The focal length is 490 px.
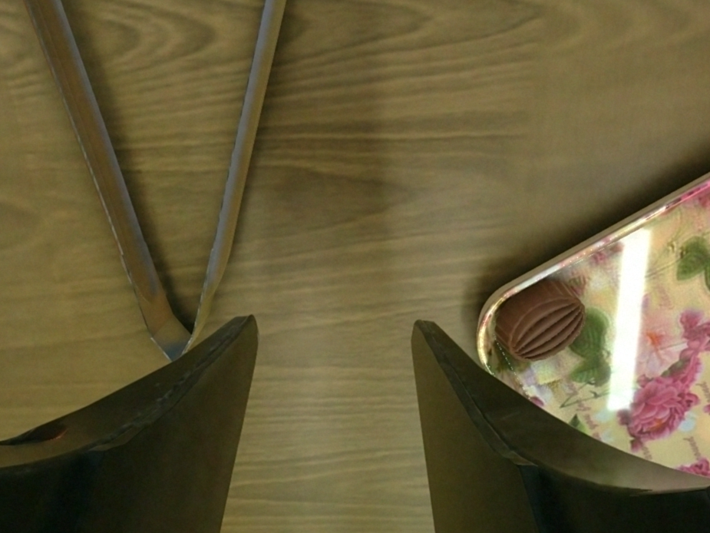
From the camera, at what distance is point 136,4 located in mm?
185

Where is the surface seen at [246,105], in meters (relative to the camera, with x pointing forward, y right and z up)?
(0.169, -0.038, 0.056)

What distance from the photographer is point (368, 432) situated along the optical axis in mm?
232

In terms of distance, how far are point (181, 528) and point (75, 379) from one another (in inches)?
6.47

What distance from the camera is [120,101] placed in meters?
0.19

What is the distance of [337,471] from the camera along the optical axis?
23.8 centimetres

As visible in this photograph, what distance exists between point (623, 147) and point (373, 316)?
12.5 cm

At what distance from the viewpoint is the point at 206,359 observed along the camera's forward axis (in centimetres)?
10.7

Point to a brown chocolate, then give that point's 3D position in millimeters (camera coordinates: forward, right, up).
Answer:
[555,316], at (192, 79, -20)

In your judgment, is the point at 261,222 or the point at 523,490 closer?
the point at 523,490

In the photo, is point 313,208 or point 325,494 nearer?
point 313,208

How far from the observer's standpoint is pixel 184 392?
90mm

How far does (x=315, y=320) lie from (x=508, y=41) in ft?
0.45

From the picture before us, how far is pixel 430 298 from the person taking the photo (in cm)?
21.5

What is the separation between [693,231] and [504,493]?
187 mm

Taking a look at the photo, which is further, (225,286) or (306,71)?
(225,286)

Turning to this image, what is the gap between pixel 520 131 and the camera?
7.74 inches

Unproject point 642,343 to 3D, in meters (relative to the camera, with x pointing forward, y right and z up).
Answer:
(0.214, 0.126, -0.034)
